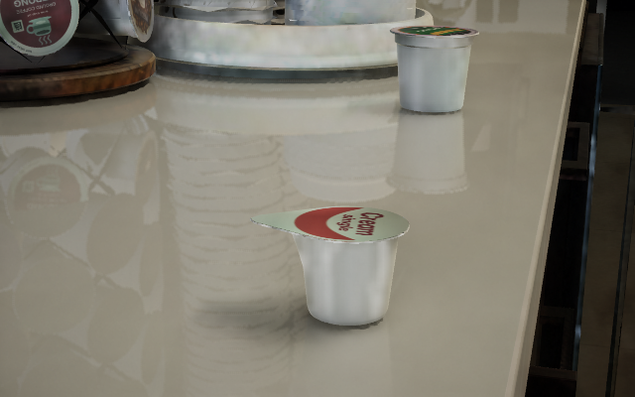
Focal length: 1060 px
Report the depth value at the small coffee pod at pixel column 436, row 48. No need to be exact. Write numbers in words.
Fifty-nine centimetres.
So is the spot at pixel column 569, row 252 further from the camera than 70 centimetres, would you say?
Yes.
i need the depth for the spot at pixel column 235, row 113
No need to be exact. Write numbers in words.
Sixty centimetres.
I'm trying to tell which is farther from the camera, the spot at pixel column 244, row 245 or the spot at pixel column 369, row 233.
The spot at pixel column 244, row 245.
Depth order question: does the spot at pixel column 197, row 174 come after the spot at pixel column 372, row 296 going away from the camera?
Yes.
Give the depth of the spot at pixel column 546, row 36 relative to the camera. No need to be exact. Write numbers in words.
Ninety-five centimetres.
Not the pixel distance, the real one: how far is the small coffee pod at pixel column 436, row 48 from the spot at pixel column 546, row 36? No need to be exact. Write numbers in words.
Thirty-nine centimetres.
